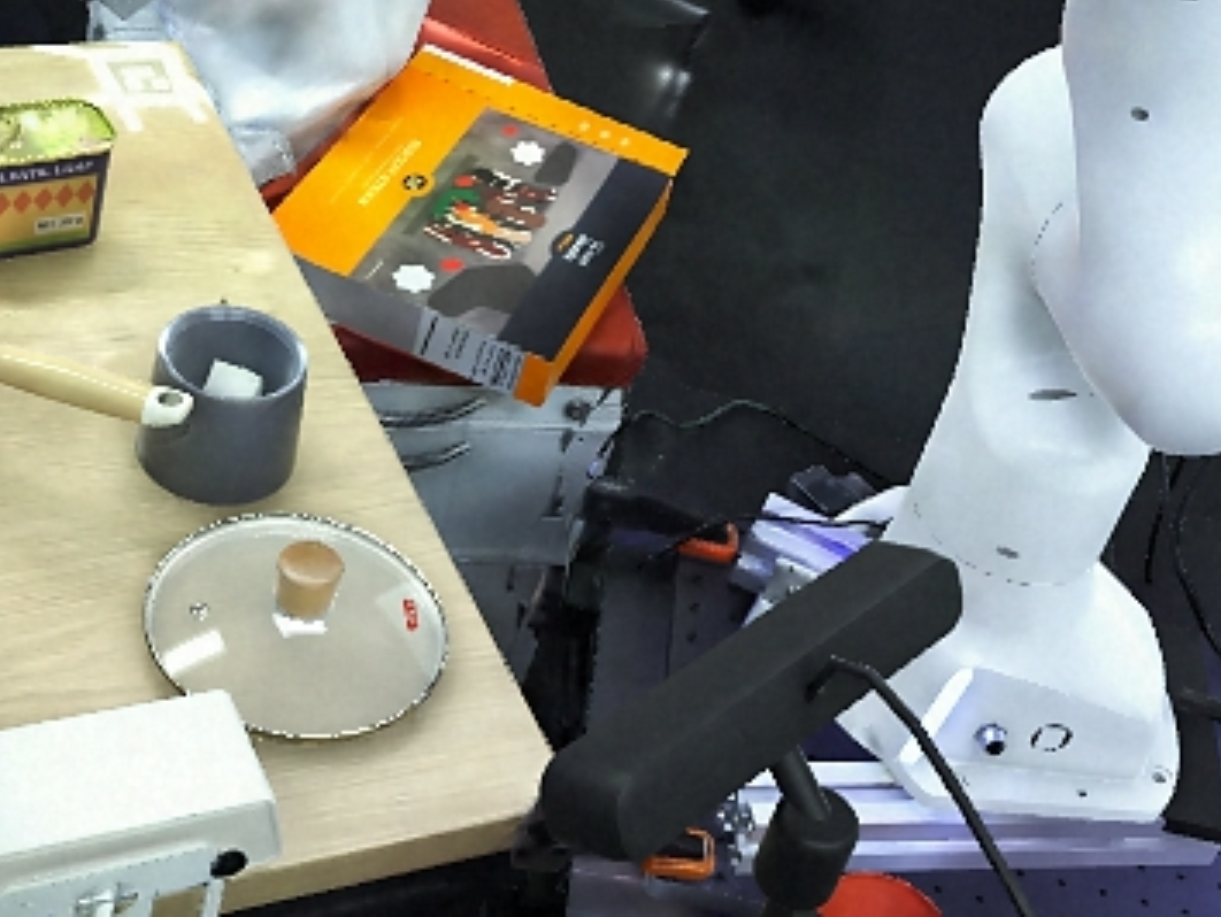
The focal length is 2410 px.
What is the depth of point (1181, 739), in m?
1.43
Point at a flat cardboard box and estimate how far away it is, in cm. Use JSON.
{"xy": [463, 260], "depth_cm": 189.2}
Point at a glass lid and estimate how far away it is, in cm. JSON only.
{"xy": [246, 625], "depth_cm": 131.2}
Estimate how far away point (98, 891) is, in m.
1.16
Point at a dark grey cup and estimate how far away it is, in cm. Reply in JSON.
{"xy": [187, 460], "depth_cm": 139.3}
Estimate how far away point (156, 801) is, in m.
1.17
